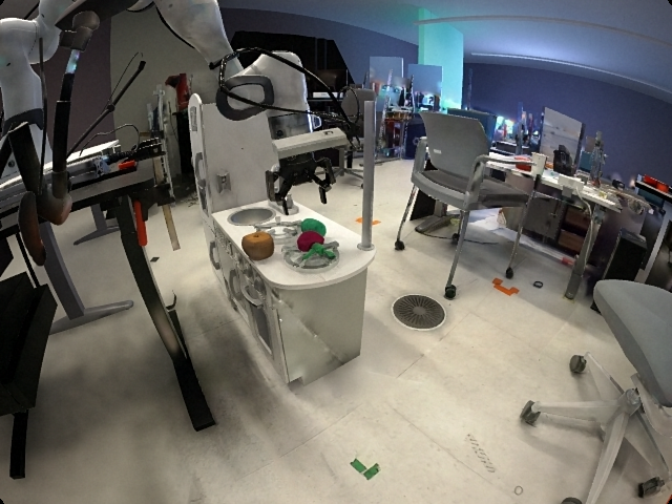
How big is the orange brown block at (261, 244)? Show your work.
Actual size ≈ 7.6 cm
Edges: (243, 251), (273, 241)
Size in the image = √((273 − 243)² + (251 − 241)²) = 32 px
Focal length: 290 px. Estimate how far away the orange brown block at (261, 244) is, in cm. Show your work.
Depth = focal length × actual size / size in the image = 290 × 7.6 / 32 = 68.9 cm
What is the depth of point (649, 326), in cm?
37.0
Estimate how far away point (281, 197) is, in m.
0.593
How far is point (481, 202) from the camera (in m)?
1.100
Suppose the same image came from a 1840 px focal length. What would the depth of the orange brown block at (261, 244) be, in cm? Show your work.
Depth = focal length × actual size / size in the image = 1840 × 7.6 / 32 = 437.0 cm
